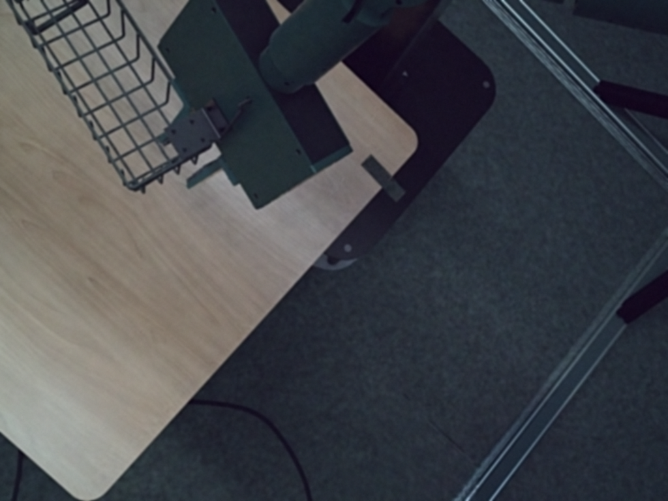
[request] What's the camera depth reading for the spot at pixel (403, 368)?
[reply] 1.49 metres
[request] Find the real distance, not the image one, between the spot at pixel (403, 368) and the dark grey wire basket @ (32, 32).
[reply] 1.04 metres
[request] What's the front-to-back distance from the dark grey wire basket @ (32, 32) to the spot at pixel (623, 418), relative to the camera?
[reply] 0.91 metres
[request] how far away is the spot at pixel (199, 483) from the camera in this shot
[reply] 1.35 metres
